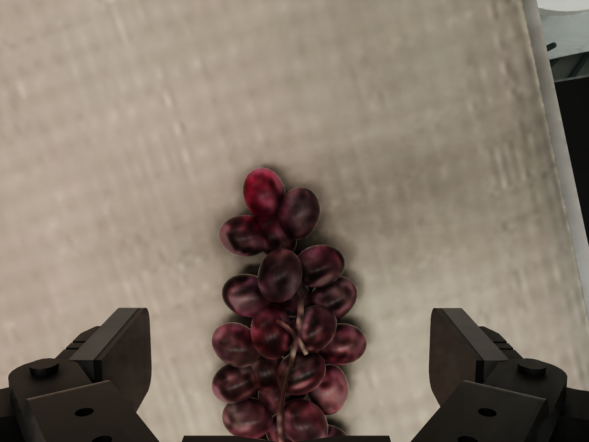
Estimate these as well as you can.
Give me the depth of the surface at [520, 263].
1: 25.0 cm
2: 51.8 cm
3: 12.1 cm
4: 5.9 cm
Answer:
1: 25.0 cm
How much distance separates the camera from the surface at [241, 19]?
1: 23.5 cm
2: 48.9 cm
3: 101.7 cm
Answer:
1: 23.5 cm
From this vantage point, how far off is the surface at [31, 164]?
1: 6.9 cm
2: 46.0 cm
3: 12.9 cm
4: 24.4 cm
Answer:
4: 24.4 cm
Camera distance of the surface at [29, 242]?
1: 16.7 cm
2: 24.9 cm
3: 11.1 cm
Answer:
2: 24.9 cm
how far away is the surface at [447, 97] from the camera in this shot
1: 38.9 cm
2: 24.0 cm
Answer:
2: 24.0 cm
